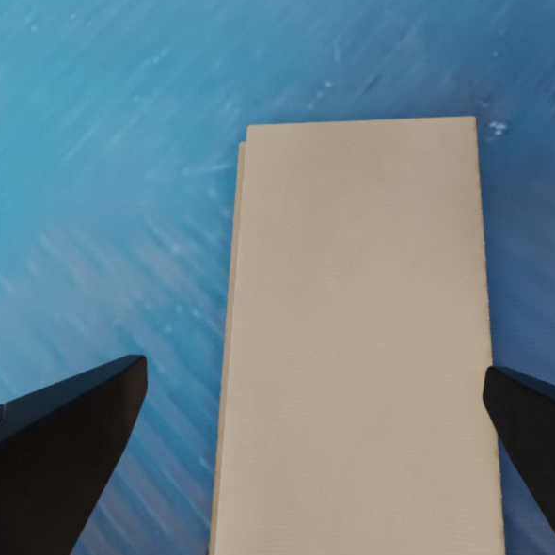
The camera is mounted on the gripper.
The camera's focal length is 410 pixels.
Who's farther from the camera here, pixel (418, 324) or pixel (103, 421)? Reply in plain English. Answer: In this photo, of pixel (418, 324) and pixel (103, 421), the more distant one is pixel (418, 324).
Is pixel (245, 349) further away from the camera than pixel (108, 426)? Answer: Yes
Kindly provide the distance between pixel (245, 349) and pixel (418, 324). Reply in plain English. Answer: From pixel (245, 349) to pixel (418, 324) it is 3 inches.
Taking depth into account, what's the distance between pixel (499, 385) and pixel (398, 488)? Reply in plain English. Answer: The actual distance between pixel (499, 385) and pixel (398, 488) is close to 3 inches.
